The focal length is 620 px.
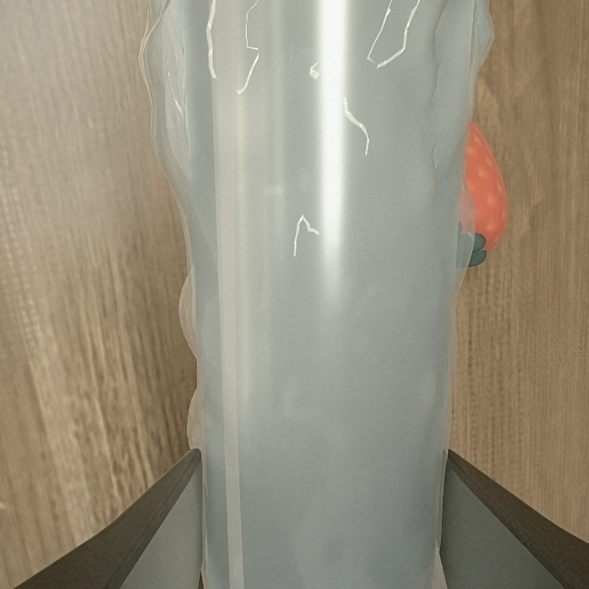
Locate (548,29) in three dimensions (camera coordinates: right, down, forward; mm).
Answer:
(87, -91, 214)

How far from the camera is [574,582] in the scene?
2.49 inches

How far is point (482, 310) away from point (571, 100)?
0.269 feet

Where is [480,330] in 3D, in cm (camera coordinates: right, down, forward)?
(7.2, 1.4, 24.1)

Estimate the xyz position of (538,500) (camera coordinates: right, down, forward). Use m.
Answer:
(0.107, 0.090, 0.270)

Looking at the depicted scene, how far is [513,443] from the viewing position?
259 millimetres

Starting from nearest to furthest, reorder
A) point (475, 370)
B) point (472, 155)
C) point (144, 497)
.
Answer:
1. point (144, 497)
2. point (472, 155)
3. point (475, 370)

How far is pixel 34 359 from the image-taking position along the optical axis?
0.677 feet

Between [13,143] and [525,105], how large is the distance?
0.171 m

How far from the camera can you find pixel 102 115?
191mm

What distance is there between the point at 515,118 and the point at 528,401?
11.4cm

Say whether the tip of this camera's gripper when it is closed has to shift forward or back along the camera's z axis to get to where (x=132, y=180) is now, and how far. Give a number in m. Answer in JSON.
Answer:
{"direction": "forward", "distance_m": 0.080}

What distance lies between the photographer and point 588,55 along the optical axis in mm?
219

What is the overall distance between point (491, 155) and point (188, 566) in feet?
0.482

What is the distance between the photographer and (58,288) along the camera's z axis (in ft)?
0.662

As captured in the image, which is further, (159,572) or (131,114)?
(131,114)

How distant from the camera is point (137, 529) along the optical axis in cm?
7.6

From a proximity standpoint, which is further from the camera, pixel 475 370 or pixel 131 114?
pixel 475 370

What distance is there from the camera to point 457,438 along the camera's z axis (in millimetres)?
252

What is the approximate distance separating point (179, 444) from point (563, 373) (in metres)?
0.157

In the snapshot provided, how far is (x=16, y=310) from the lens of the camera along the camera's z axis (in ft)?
0.659

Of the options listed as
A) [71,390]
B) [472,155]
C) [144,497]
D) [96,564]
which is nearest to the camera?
[96,564]

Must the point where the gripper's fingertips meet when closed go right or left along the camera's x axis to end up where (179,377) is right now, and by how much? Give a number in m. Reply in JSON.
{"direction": "left", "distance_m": 0.044}

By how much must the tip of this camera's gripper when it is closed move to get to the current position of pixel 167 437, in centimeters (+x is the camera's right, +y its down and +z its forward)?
(-5.0, 2.0, 10.7)

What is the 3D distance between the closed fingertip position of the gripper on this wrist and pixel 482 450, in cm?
16.1

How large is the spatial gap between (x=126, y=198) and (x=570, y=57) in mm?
161

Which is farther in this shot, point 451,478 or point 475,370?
point 475,370
